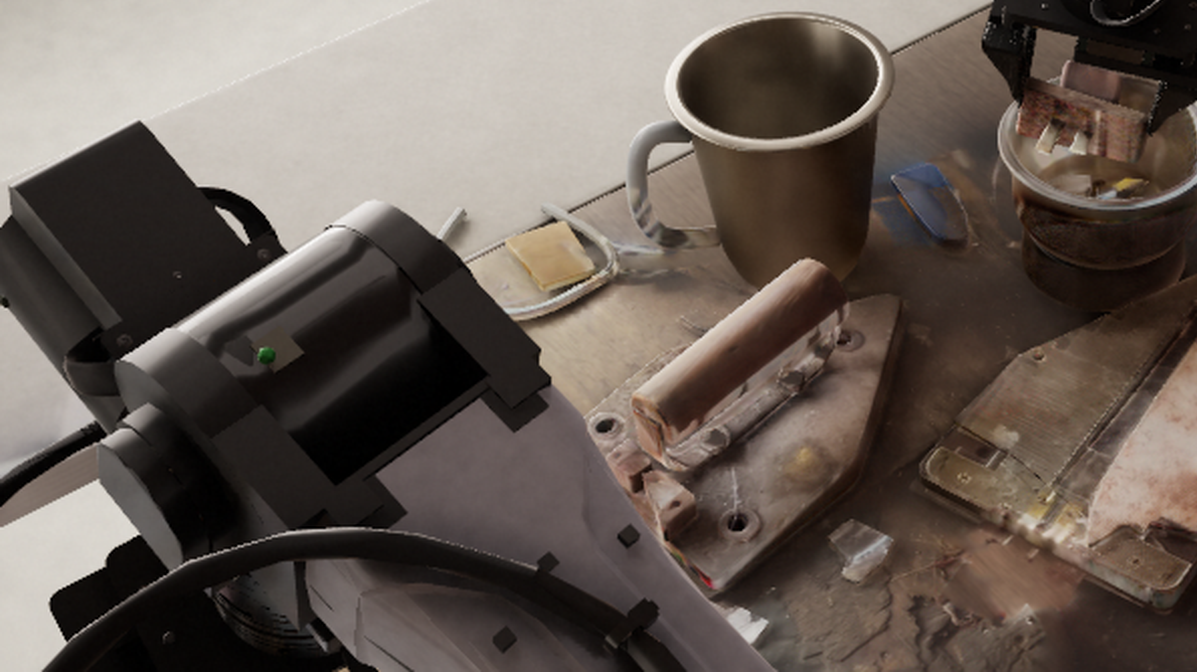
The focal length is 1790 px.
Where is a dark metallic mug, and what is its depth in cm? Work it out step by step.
Position in the image: (767, 170)
Opposite edges: (734, 269), (780, 12)
Size in the image = sqrt((780 - 734)^2 + (269 - 12)^2) = 261 px
True size ≈ 17.0 cm
Distance from the camera = focal length * true size / size in the image = 1790 * 17.0 / 261 = 116.6 cm
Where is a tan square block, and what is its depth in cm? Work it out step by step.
Position in the image: (562, 262)
Opposite edges: (523, 266), (581, 247)
Size in the image = sqrt((581 - 523)^2 + (266 - 247)^2) = 61 px
True size ≈ 4.1 cm
Distance from the camera = focal length * true size / size in the image = 1790 * 4.1 / 61 = 120.3 cm
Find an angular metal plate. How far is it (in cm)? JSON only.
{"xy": [1153, 451], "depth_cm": 103.0}
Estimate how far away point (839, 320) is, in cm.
105.8
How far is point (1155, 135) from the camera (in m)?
1.170
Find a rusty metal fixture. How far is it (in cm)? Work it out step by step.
Position in the image: (703, 431)
Opposite edges: (710, 331), (840, 496)
Size in the image = sqrt((840 - 710)^2 + (496 - 331)^2) = 210 px
True size ≈ 12.5 cm
Distance from the camera = focal length * true size / size in the image = 1790 * 12.5 / 210 = 106.5 cm
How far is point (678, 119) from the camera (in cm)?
108.7
